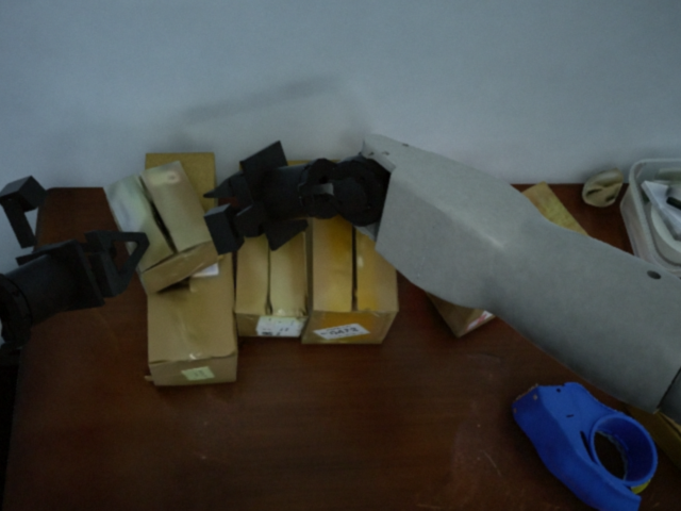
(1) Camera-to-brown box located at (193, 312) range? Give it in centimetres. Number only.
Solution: 81.3
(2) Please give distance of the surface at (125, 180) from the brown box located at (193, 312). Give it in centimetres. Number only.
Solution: 16.6
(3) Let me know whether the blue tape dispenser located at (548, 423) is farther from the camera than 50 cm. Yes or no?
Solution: Yes.
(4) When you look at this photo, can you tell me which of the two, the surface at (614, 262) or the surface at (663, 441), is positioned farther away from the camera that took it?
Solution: surface at (663, 441)
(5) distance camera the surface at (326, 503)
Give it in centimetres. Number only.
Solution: 83.0
